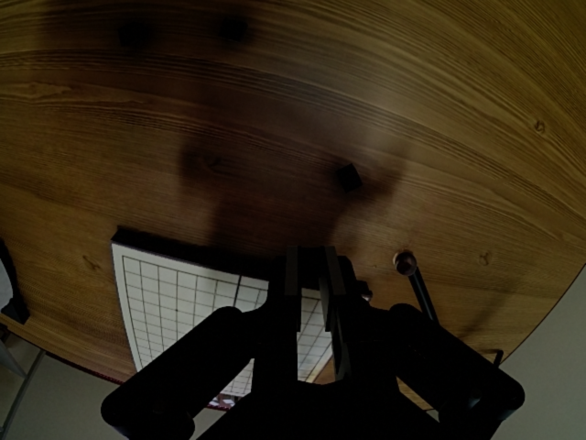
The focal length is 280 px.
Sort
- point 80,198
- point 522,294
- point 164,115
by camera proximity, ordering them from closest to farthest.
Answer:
point 164,115 < point 80,198 < point 522,294

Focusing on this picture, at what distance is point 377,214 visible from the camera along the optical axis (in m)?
0.178

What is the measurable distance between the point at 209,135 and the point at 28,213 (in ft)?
0.599

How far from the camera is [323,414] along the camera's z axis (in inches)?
2.41

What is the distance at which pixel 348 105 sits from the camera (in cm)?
14.4

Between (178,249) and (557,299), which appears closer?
(178,249)

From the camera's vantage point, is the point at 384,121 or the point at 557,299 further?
the point at 557,299

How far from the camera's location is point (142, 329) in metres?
0.209

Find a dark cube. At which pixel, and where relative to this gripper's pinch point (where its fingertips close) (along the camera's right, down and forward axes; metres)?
(134, 34), offset (-0.090, -0.119, -0.027)

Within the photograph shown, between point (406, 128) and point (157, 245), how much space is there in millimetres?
174

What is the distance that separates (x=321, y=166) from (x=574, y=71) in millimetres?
226

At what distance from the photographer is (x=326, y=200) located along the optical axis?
0.172 metres

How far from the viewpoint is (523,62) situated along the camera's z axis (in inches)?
4.87

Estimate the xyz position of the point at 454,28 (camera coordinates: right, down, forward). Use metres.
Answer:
(0.093, -0.110, 0.118)

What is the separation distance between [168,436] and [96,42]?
19.1 centimetres

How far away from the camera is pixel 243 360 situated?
96 mm

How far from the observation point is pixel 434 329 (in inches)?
3.30

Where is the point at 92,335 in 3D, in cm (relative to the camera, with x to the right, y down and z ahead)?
(-22.4, 12.8, 24.3)
